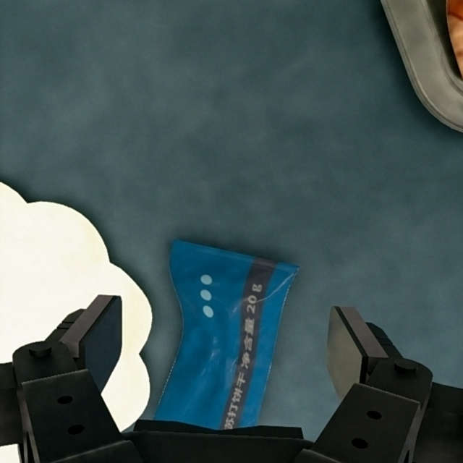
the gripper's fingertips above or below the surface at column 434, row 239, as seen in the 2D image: below
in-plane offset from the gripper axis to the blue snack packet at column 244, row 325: right 0.7 centimetres; down 2.8 centimetres
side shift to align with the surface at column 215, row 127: left 0.7 centimetres
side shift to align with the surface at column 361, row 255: right 6.5 centimetres
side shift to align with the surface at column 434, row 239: right 10.0 centimetres
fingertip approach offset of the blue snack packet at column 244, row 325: 6.5 centimetres
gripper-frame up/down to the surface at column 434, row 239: up 1.1 centimetres
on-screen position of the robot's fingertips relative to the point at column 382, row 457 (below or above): above
